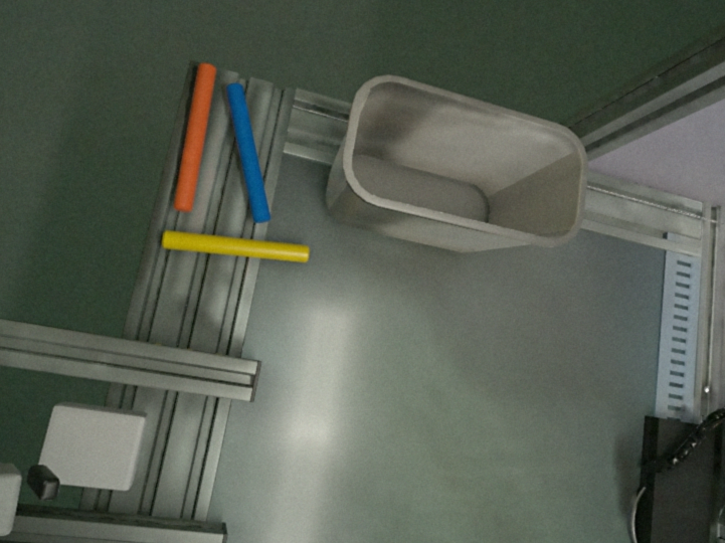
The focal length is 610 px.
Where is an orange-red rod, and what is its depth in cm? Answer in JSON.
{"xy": [196, 143], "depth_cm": 47.4}
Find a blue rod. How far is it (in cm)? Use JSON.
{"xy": [245, 139], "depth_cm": 48.5}
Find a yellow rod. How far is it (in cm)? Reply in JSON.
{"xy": [289, 248], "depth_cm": 48.2}
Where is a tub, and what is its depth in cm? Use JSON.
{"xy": [524, 164], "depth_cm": 48.7}
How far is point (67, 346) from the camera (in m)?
0.420
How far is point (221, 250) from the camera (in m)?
0.469
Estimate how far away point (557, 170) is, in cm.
46.0
